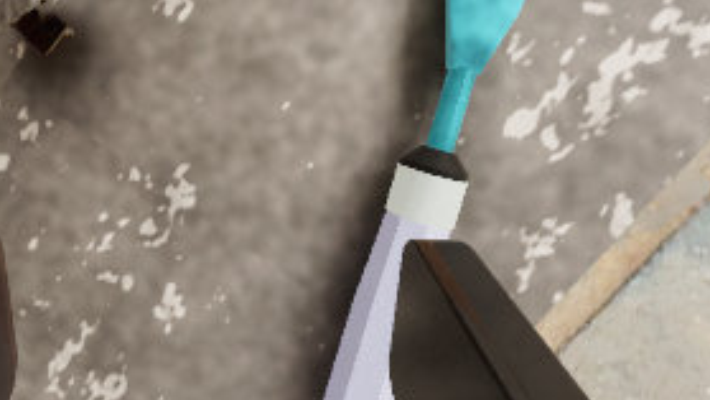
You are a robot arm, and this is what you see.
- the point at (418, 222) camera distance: 6.8 inches
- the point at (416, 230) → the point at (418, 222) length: 0.1 inches
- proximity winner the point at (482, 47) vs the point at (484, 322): the point at (484, 322)
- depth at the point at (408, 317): 2.8 inches
